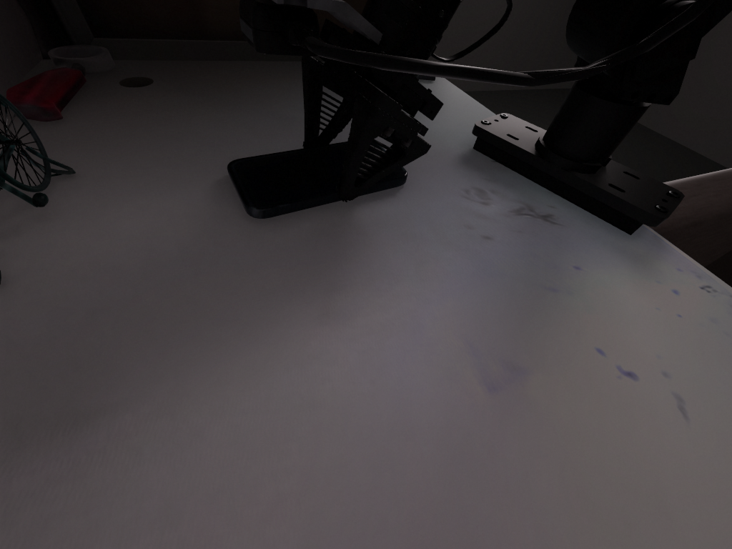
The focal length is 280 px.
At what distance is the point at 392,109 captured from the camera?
18.2cm

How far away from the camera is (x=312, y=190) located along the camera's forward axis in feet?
0.784

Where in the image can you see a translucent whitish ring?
(96, 58)

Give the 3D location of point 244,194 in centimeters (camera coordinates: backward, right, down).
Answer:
(-22.7, -9.7, -6.4)

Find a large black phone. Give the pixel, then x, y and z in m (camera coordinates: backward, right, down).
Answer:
(319, 168), at (-0.261, -0.042, -0.097)

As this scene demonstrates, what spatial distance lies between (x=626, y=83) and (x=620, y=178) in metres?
0.094

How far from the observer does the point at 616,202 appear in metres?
0.253

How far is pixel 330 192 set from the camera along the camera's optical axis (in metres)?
0.239

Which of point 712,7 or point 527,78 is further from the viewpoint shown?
point 712,7

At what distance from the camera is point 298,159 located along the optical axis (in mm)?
268

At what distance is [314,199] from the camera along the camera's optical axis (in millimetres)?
234

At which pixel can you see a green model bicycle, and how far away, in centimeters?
(36, 199), 19.4 centimeters

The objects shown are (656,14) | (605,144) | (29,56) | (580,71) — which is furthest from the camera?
(29,56)

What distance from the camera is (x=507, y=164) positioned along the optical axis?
1.036 feet

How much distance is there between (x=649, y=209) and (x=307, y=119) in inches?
12.16

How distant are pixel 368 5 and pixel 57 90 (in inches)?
13.79

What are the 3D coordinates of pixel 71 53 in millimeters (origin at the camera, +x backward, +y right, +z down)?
(-383, -396, -298)

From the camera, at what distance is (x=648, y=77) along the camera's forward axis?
0.201m

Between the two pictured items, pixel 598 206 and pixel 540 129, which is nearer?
pixel 598 206

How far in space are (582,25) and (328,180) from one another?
9.15 inches
